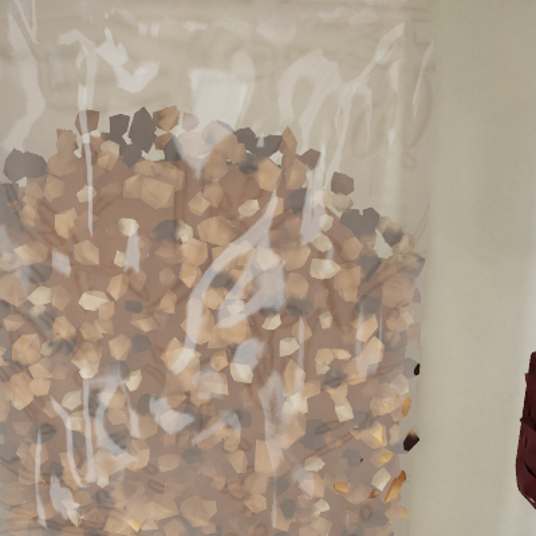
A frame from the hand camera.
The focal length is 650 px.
<question>To line the hand up with the spot at x=487, y=44, how far left or right, and how far up or down, in centimeters? Return JSON. Use signs: + is right and down.</question>
<answer>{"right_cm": 5.0, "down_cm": -4.5}</answer>
<question>How do I reposition the tool tip sideways and up or down so it's aimed at the spot at x=533, y=189, in centimeters? Return JSON. Positive means right and down.</question>
<answer>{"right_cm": 5.6, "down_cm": -2.1}</answer>
<question>How far is the spot at x=533, y=189 beyond where the jaws currently end, along the gripper axis, in centimeters? Return JSON.</question>
<answer>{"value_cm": 4.2}</answer>
<question>What distance is the spot at x=487, y=44 from the camera at, in centimeters? Return JSON.</question>
<answer>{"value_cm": 11.2}</answer>
